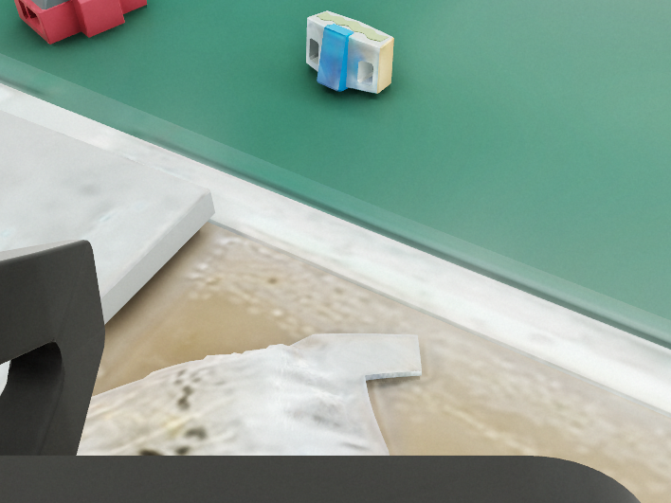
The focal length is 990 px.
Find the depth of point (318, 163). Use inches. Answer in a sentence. From the lens, point (318, 163) is about 14.3 in away.
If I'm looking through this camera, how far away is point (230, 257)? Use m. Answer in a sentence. The range from the camera to point (230, 257) is 0.325 m.
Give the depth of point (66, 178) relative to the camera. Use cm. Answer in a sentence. In camera coordinates, point (66, 178) has a depth of 33.3 cm.
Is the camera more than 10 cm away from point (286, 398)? Yes.
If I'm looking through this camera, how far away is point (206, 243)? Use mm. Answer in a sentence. In this image, the depth of point (206, 243) is roughly 330 mm.
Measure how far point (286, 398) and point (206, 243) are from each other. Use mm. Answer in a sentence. Going straight from point (286, 398) to point (206, 243) covers 83 mm.
